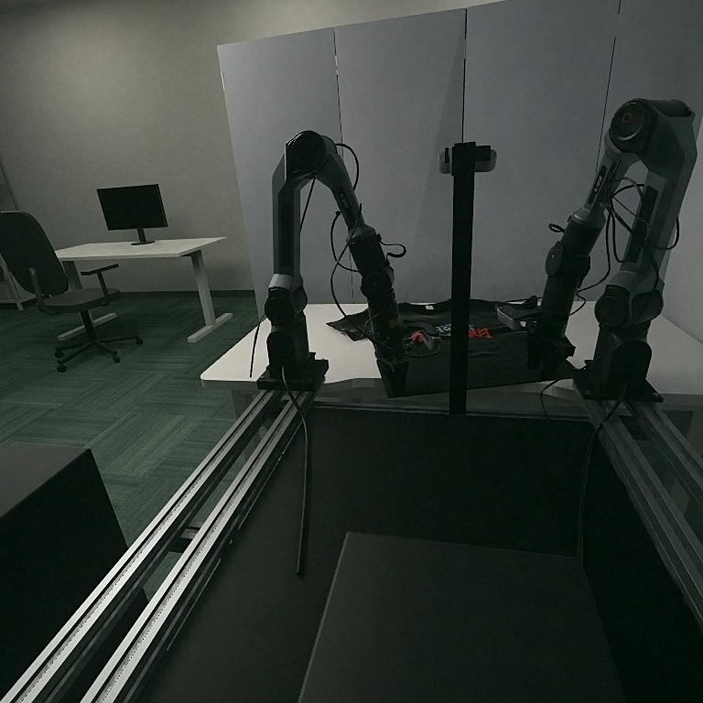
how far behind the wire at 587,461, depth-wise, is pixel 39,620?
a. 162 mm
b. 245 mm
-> a
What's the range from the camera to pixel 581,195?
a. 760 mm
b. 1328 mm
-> b
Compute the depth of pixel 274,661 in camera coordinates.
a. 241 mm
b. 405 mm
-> b
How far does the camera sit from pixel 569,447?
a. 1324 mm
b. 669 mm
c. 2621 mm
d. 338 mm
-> b
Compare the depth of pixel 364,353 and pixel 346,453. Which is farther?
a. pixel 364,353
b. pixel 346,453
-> a
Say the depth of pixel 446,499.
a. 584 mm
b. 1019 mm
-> a
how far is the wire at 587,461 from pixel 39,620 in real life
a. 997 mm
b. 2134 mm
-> a
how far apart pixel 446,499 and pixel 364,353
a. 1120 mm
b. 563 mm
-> b
